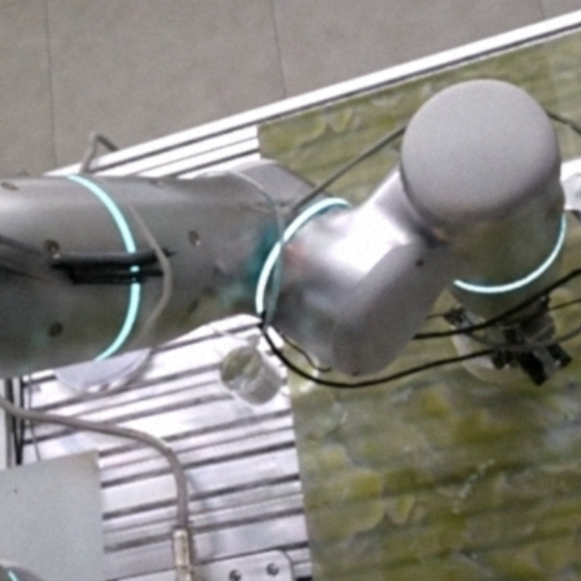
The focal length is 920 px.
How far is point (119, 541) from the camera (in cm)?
111.7
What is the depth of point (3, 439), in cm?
119.9
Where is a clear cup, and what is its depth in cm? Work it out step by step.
Position in the image: (264, 378)
Edge pixels: (207, 361), (282, 383)
Size in the image = sqrt((282 - 207)^2 + (383 - 361)^2) = 78 px
True size ≈ 9.5 cm
Depth = focal length * true size / size in the image = 920 * 9.5 / 78 = 112.1 cm
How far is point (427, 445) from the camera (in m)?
1.05
